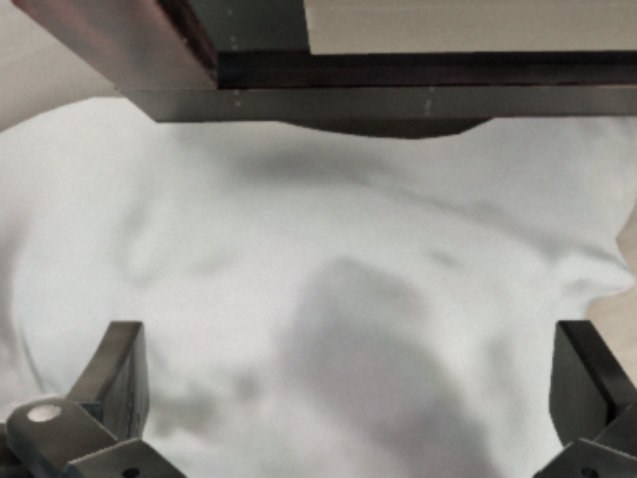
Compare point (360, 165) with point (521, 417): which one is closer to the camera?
point (521, 417)
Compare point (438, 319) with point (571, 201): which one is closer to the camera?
point (438, 319)
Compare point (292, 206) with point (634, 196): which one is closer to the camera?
point (292, 206)
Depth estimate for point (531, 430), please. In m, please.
0.20 meters
